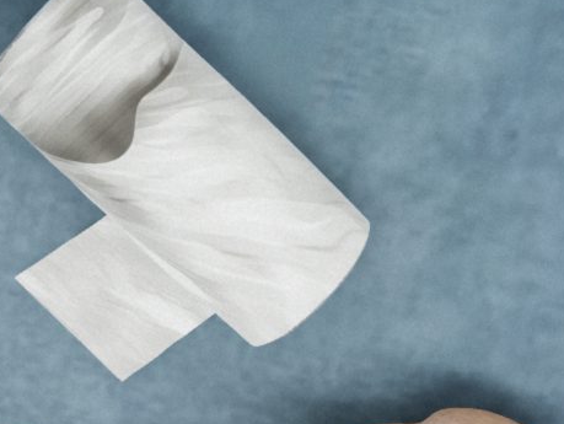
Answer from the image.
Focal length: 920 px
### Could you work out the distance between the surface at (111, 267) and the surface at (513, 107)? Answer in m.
about 0.179 m

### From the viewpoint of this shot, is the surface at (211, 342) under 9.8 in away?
no

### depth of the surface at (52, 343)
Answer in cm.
about 40.9 cm

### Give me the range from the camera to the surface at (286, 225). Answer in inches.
about 12.8 in

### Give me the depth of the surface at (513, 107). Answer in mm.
about 370 mm

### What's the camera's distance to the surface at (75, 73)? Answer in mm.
about 306 mm

